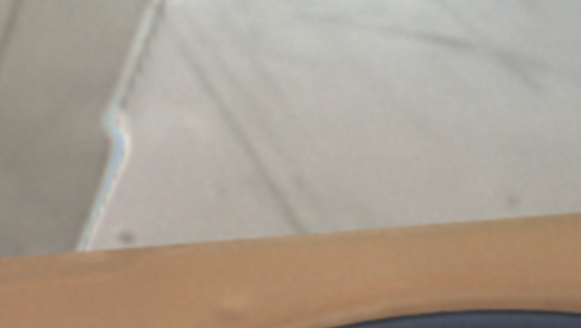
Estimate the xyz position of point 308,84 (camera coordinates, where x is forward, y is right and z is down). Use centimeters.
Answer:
(77.9, 0.7, -3.0)

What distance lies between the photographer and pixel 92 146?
0.784 metres

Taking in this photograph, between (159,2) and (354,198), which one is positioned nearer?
(354,198)

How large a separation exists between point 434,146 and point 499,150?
0.024 metres

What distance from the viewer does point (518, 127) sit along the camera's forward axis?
0.756m

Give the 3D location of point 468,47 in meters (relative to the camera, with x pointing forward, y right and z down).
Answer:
(0.773, 0.066, -0.043)

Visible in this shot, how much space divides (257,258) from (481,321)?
69 mm

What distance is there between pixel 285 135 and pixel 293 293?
0.705 ft

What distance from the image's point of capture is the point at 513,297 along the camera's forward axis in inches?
21.69

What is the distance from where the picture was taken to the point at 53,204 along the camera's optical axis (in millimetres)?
777

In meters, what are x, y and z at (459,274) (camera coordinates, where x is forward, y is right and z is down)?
(0.556, 0.045, 0.030)

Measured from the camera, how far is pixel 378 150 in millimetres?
763

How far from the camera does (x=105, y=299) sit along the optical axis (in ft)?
1.872

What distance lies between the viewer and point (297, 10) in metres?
0.793

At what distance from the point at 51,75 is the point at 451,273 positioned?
28.5 centimetres

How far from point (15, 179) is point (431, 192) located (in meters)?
0.157

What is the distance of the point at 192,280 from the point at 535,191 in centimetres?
21.2

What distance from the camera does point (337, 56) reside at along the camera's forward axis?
0.782 meters

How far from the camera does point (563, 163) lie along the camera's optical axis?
0.748 m
